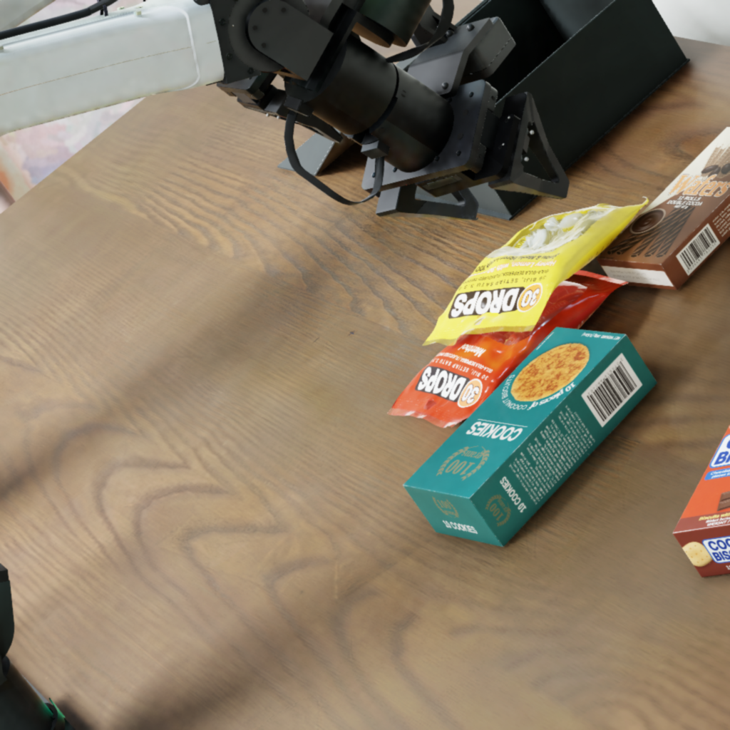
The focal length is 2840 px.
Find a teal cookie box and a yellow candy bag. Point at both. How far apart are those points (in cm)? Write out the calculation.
Teal cookie box: pixel (573, 400), depth ≈ 181.4 cm
Yellow candy bag: pixel (510, 281), depth ≈ 195.8 cm
Gap in the image plane ≈ 8.6 cm
Depth gap = 195.8 − 181.4 = 14.4 cm
Total distance = √(gap in the image plane² + depth gap²) = √(8.6² + 14.4²) = 16.8 cm
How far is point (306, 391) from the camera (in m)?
2.141
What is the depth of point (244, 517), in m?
2.029
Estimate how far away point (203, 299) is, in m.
2.400
